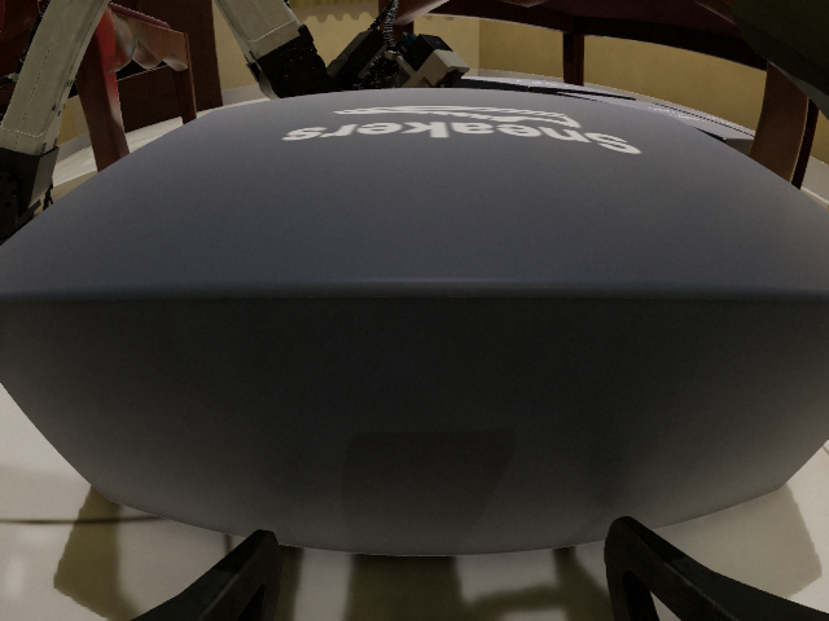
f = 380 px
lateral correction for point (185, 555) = 9.8 cm left
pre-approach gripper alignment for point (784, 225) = 9.6 cm right and 8.8 cm up
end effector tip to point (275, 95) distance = 37.3 cm
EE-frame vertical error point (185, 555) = 3.8 cm down
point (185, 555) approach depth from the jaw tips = 1.0 cm
